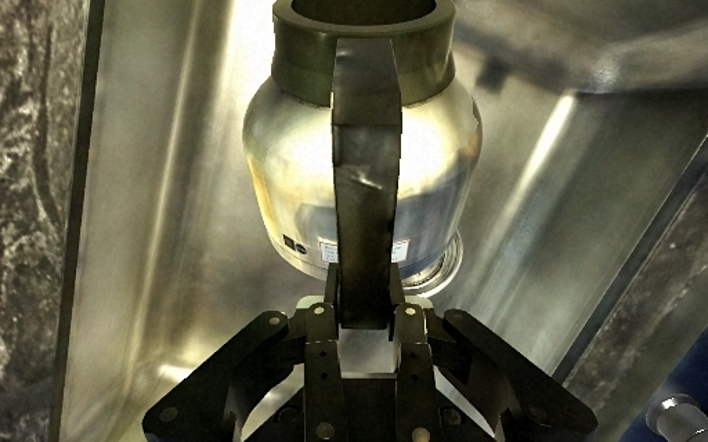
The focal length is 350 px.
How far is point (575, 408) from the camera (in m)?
0.104
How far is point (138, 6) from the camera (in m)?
0.230
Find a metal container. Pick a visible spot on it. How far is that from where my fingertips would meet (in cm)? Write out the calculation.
Where the fingertips would meet: at (363, 278), depth: about 19.2 cm
Metal container: at (357, 156), depth: about 12.2 cm
Ahead = object depth - fingertip depth = 12.2 - 19.2 = -7.0 cm
Right of the fingertips: about -0.4 cm
Down from the fingertips: about -5.5 cm
Straight-line distance = sqrt(ahead^2 + right^2 + down^2) = sqrt((-7.0)^2 + (-0.4)^2 + (-5.5)^2) = 8.9 cm
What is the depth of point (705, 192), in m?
0.230
